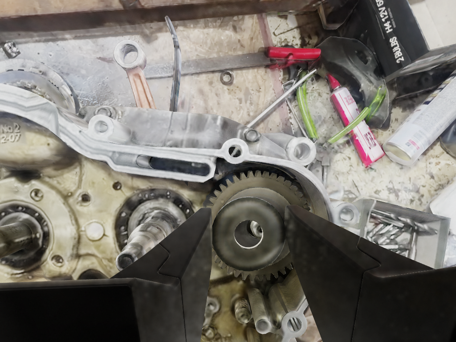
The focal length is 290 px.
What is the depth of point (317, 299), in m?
0.082
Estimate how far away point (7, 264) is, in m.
0.161
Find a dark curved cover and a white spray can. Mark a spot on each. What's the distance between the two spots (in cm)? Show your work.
Dark curved cover: pixel (342, 52), depth ≈ 35.1 cm
White spray can: pixel (410, 141), depth ≈ 35.1 cm
Offset across the image ≈ 13.7 cm
Depth offset = 35.1 - 35.1 = 0.0 cm
Total distance = √(offset across the image² + depth offset²) = √(13.7² + 0.0²) = 13.7 cm
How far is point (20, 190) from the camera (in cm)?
15.9
